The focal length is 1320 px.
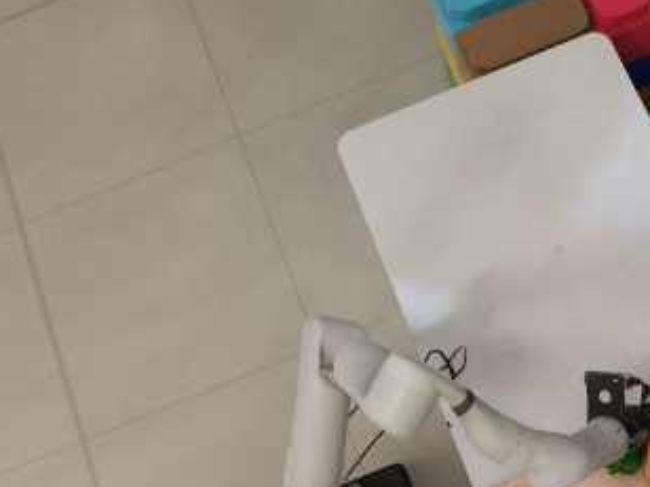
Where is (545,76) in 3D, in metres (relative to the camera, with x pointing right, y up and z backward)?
(0.443, 0.334, -2.653)

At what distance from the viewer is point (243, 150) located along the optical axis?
3.353 meters

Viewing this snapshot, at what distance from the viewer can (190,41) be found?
137.74 inches

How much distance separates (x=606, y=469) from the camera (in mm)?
2331

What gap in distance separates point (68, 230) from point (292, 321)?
2.115ft

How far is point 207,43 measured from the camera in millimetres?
3487

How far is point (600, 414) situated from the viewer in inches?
84.24

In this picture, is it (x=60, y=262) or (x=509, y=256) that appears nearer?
(x=509, y=256)

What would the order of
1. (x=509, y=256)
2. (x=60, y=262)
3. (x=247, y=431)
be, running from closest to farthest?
1. (x=509, y=256)
2. (x=247, y=431)
3. (x=60, y=262)

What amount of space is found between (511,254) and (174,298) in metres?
1.025

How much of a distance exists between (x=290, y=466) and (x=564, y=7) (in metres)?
1.198

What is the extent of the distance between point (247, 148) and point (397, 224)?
853 millimetres

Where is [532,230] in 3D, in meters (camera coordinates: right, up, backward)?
(0.401, 0.024, -2.540)

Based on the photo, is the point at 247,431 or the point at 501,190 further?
the point at 247,431

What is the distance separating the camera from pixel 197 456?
10.120ft

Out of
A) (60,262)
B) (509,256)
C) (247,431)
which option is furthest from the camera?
(60,262)

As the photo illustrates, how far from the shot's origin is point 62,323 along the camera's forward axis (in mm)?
3273

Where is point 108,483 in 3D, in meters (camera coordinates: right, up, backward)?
(-0.510, -0.568, -3.100)

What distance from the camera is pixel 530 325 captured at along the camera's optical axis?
2.473 m

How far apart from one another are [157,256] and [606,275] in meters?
1.249

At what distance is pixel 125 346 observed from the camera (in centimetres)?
321.9

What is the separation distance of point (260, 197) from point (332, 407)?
3.916 feet
